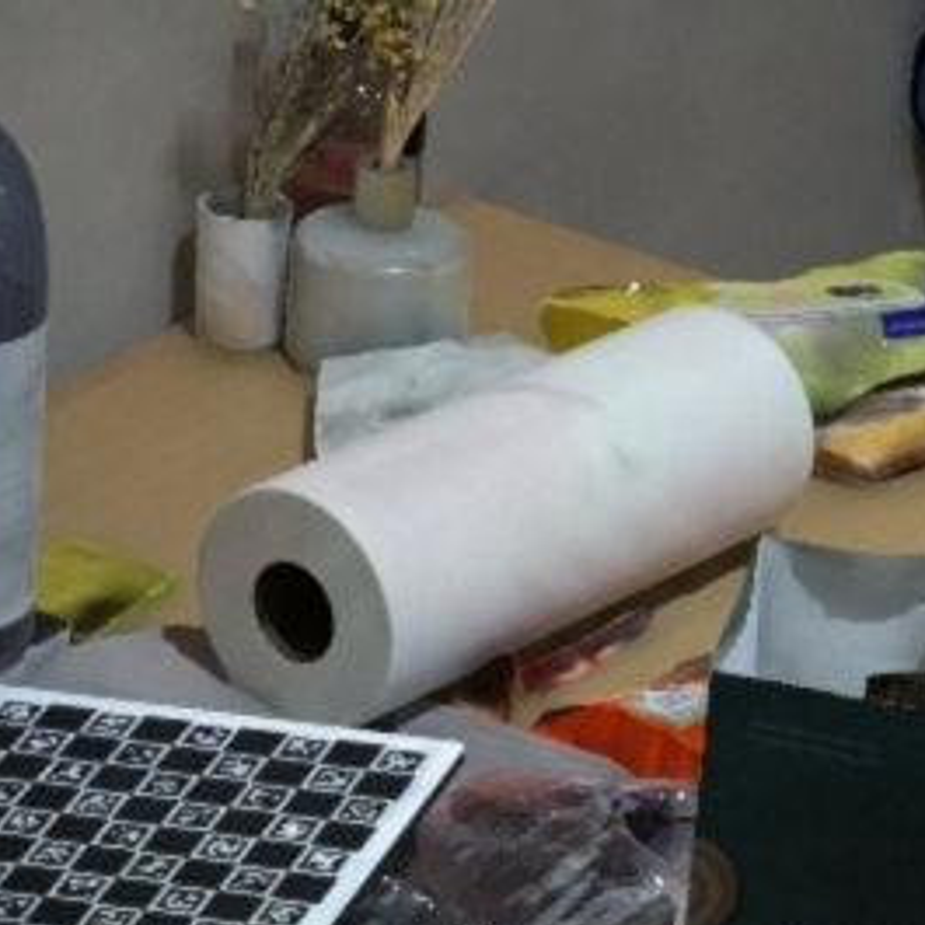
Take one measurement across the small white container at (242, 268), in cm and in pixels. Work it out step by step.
Real size ≈ 4.1 cm
Edge pixels: (195, 266), (285, 271)
Apparent size = sqrt((285 - 195)^2 + (271 - 266)^2) = 90 px
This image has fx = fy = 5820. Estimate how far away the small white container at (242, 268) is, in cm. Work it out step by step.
Distance = focal length * real size / apparent size = 5820 * 4.1 / 90 = 265.1 cm
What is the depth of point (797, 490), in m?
2.503
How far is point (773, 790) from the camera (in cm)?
183.5
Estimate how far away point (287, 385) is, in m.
2.641
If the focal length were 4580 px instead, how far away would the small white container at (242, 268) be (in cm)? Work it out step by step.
Distance = focal length * real size / apparent size = 4580 * 4.1 / 90 = 208.6 cm
